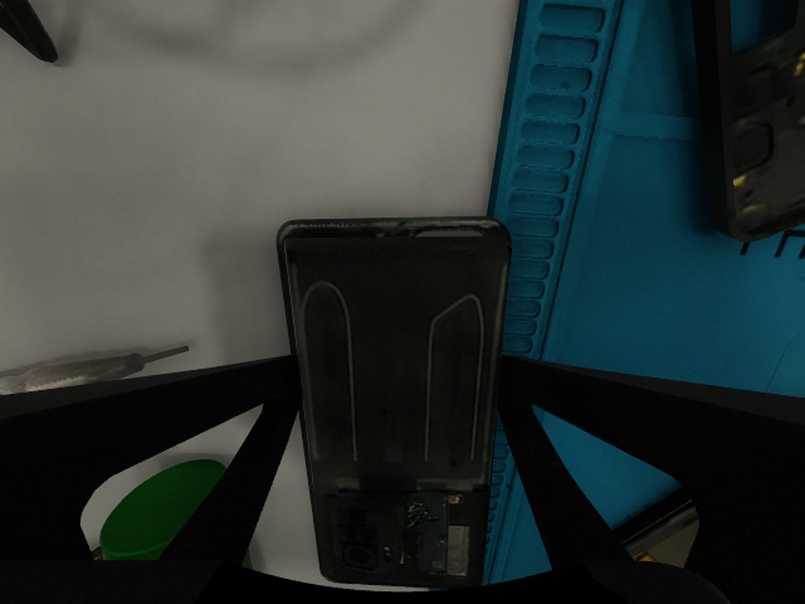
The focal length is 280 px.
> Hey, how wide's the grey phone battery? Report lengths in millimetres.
Looks like 62 millimetres.
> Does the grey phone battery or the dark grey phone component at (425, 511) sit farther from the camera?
The dark grey phone component, I'd say.
